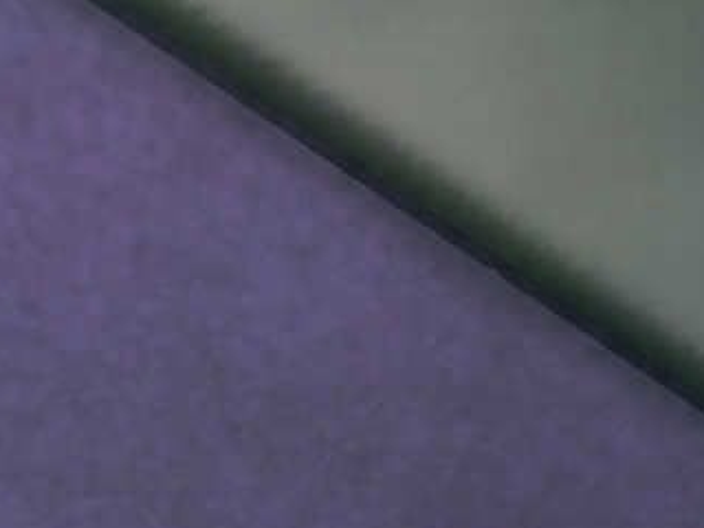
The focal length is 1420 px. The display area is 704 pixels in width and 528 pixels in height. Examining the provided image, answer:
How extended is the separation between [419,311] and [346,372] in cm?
1.3

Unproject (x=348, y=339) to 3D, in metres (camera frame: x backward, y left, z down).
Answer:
(-0.173, 0.000, 0.009)

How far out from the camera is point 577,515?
0.18 meters

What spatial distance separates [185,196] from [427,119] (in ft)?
0.10

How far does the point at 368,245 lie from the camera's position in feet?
0.55

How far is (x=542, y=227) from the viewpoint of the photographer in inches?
6.67

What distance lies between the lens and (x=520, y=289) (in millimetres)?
168

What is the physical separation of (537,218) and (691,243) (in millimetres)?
18

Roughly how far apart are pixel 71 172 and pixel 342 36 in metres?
0.04

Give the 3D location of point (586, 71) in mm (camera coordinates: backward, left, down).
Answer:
(-160, -26, -21)

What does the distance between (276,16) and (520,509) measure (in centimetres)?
6.9

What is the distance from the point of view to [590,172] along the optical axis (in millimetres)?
166

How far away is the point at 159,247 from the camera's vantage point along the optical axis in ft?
0.56

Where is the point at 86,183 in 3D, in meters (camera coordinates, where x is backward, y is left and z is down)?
(-0.167, 0.031, -0.010)

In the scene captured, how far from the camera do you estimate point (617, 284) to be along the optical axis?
0.17 m

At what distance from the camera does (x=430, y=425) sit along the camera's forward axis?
17.7 centimetres

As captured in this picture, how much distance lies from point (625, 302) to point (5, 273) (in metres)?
0.07

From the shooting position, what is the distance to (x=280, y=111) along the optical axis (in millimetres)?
162
